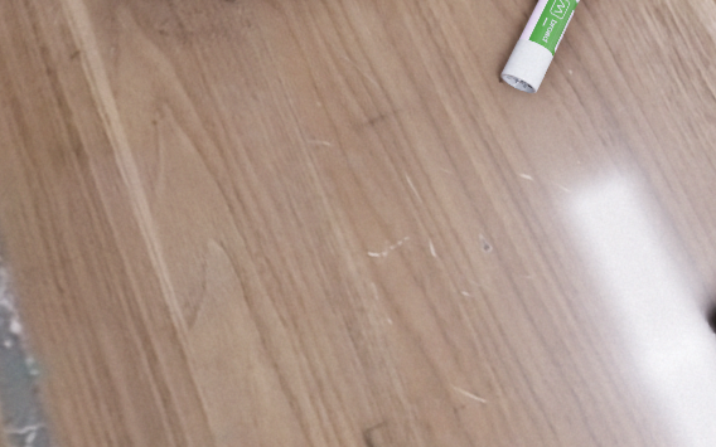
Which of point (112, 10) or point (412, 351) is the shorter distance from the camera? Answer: point (412, 351)
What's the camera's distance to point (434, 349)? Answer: 324 millimetres
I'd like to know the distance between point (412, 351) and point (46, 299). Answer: 169 millimetres
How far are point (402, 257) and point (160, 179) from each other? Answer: 120 millimetres
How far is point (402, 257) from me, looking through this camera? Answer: 332 millimetres
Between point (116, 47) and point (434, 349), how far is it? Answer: 212 millimetres
